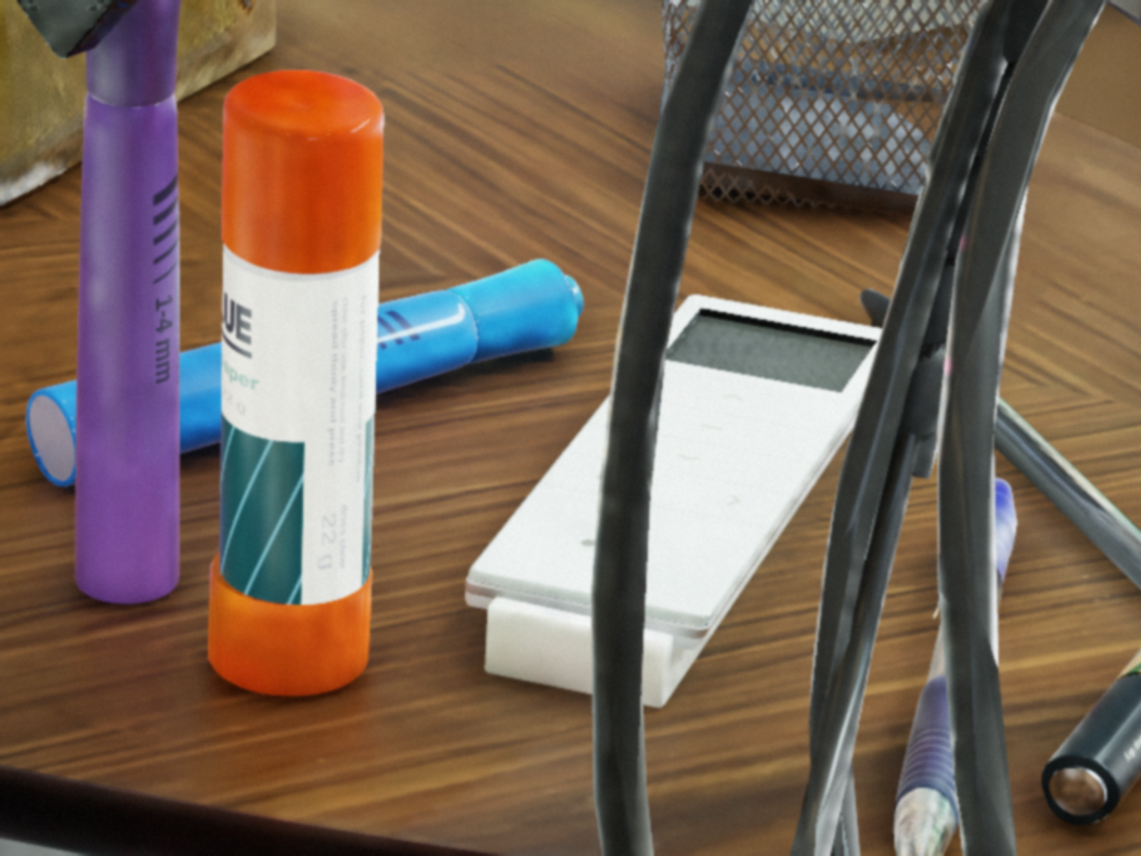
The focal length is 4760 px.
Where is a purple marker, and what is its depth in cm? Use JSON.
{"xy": [146, 387], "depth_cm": 82.0}
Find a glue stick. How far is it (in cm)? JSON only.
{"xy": [309, 351], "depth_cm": 78.3}
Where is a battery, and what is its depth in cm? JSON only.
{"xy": [1125, 734], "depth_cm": 79.2}
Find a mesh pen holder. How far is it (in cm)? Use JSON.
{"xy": [828, 144], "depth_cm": 104.4}
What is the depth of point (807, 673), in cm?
83.1
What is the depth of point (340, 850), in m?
0.776
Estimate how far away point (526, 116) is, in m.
1.055
